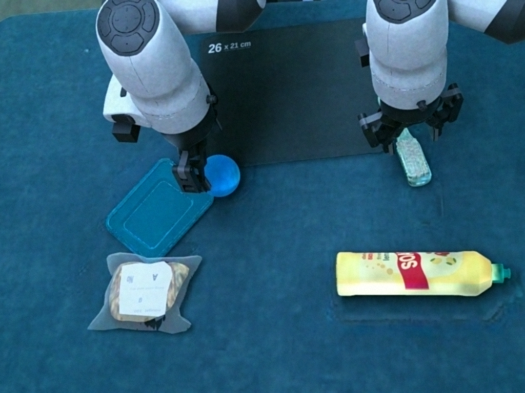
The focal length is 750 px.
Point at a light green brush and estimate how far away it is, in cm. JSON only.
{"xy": [416, 155], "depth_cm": 108.7}
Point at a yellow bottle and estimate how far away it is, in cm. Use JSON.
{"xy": [473, 265], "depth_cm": 97.1}
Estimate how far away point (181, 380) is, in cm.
104.7
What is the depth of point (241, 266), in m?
1.10
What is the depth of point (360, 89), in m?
1.17
